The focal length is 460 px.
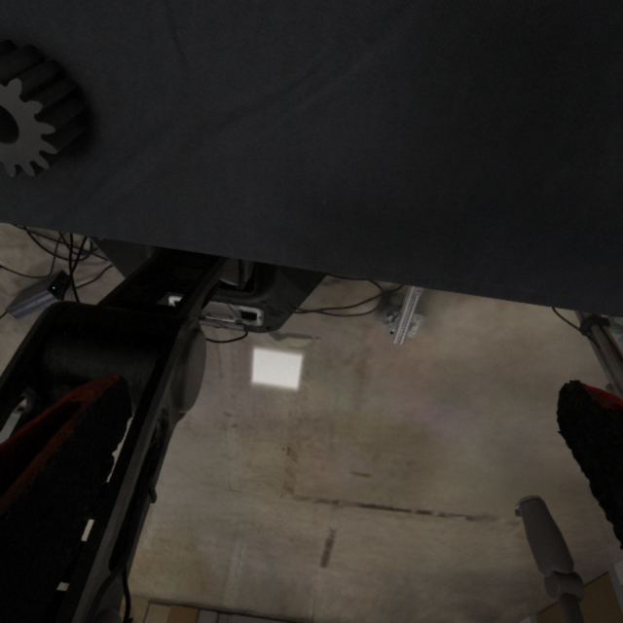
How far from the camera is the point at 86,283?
4.845 ft

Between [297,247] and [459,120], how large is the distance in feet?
0.291

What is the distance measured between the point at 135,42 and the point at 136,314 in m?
0.418

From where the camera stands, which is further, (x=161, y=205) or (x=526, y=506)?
(x=526, y=506)

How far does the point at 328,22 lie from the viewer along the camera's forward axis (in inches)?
6.13

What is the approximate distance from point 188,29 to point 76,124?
0.198 ft

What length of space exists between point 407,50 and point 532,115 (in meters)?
0.053

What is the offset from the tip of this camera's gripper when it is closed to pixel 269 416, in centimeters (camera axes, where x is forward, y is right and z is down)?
(180.5, -18.2, 41.2)

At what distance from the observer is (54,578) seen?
7.1 centimetres

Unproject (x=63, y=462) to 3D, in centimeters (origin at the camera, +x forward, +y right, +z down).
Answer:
(7.4, -4.0, 2.4)

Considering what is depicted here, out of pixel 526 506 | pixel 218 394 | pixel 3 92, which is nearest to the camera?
pixel 3 92

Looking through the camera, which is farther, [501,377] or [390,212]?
[501,377]

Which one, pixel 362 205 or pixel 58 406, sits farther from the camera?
pixel 362 205

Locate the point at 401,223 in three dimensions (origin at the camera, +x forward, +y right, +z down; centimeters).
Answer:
(20.5, 4.0, -3.9)

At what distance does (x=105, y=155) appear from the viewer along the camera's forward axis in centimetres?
19.7

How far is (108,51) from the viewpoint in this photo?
16.8 cm

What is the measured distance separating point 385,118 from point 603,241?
0.112 meters

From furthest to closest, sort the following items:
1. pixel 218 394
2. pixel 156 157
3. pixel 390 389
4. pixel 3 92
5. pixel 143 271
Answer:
1. pixel 218 394
2. pixel 390 389
3. pixel 143 271
4. pixel 156 157
5. pixel 3 92

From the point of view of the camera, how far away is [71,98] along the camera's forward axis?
0.181 meters

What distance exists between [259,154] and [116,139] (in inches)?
2.38

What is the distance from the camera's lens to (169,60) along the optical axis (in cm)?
16.9

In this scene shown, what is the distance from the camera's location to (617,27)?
0.149 meters

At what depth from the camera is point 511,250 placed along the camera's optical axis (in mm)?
210

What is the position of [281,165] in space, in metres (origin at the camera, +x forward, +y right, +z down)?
(0.192, -0.012, -0.061)

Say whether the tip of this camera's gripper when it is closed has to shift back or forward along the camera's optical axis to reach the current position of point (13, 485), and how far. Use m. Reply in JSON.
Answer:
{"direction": "back", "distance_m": 0.030}

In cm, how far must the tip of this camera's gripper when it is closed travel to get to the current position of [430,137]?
12.8

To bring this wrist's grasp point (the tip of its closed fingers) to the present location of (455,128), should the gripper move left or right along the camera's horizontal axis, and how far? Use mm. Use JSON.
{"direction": "right", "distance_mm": 49}
